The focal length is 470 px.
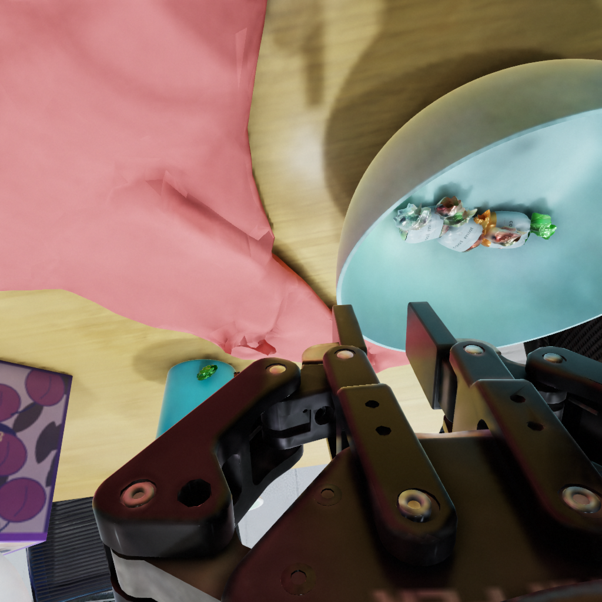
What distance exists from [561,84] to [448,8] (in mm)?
55

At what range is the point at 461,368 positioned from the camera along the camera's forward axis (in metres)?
0.117

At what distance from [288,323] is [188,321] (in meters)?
0.069

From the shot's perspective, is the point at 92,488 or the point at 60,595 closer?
the point at 92,488

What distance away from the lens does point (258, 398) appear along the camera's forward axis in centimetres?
10.7

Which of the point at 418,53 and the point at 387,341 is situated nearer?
the point at 418,53

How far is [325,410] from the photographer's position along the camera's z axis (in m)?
0.126

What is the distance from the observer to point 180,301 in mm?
262

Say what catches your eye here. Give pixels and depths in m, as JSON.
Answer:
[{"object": "mint", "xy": [463, 241], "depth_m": 0.271}]

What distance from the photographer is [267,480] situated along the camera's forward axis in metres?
0.116

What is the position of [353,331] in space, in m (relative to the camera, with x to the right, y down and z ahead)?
(0.016, 0.009, 0.144)

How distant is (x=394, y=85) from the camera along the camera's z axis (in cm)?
19.9

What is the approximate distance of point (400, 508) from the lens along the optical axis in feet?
0.226

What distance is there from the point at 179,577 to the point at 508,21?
211 millimetres

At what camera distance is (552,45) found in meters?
0.191

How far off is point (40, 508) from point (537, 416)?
14.54 inches

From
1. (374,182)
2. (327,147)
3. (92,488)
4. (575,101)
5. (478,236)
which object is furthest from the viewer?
(92,488)

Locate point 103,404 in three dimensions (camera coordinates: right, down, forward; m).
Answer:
(-0.199, 0.104, 0.469)
